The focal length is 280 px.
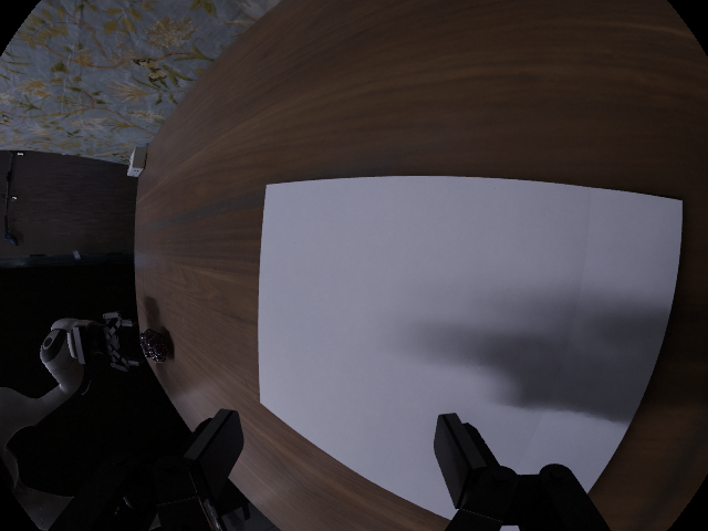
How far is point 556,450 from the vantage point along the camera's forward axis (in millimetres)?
95

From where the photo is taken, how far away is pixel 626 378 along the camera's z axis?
76mm

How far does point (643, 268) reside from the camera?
74 mm

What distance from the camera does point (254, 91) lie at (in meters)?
0.257

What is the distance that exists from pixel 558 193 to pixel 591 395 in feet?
0.311

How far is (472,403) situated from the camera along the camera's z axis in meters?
0.129

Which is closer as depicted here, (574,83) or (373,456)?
(574,83)

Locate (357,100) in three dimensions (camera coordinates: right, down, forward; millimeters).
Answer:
(3, -114, 172)

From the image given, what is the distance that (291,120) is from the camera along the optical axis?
0.216 meters

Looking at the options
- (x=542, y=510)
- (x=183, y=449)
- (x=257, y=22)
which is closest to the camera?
(x=542, y=510)

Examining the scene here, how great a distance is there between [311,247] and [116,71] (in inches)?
21.38

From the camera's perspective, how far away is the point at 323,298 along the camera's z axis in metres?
0.194

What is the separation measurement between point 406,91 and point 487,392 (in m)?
0.177

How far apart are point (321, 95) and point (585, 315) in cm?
22.4

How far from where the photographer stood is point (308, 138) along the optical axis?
0.667 ft

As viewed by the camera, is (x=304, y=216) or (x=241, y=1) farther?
(x=241, y=1)

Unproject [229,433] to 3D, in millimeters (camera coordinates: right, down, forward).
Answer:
(-50, 67, 92)
